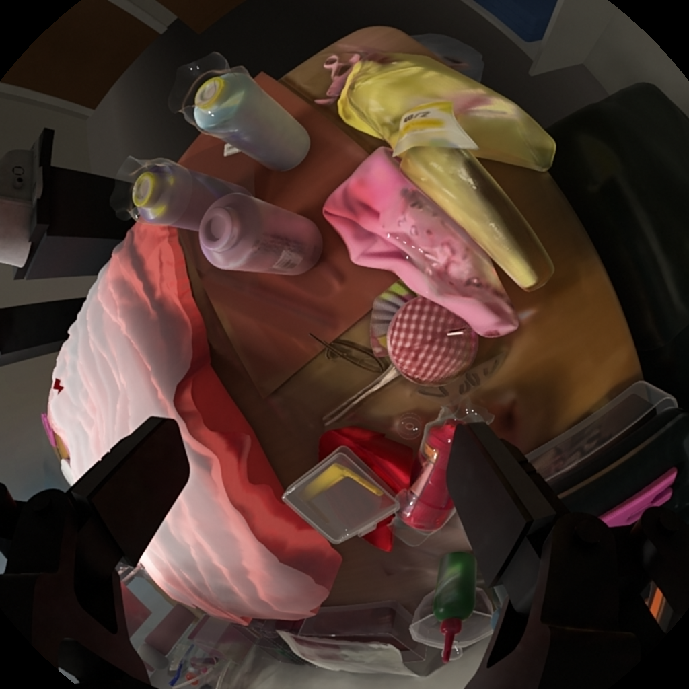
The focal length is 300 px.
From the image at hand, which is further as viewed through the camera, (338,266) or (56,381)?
(56,381)

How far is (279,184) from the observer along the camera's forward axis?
0.255 meters

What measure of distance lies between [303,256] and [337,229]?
41mm

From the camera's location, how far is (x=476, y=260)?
0.192 metres

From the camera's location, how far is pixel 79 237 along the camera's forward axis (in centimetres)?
31.0

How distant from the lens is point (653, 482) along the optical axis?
0.126m

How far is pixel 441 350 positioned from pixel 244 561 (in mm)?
288

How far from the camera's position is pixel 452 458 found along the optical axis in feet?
0.238

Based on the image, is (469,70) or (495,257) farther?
(469,70)

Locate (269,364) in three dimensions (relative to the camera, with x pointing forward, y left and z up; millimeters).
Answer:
(291, 75, -20)

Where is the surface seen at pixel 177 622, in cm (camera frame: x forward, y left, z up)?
(48.1, 46.7, -78.0)

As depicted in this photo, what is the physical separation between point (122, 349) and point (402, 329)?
328 millimetres

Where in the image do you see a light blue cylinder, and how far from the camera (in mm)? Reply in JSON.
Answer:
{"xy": [258, 122], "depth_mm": 168}

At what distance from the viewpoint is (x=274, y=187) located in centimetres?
25.7

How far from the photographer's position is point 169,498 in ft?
0.205

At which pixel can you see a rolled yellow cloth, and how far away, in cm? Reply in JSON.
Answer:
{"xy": [447, 174], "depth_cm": 16.6}

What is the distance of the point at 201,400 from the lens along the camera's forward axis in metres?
0.285

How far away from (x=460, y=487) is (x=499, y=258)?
171mm

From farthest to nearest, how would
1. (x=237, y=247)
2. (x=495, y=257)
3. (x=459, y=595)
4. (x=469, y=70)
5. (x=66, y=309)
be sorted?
1. (x=66, y=309)
2. (x=469, y=70)
3. (x=459, y=595)
4. (x=495, y=257)
5. (x=237, y=247)
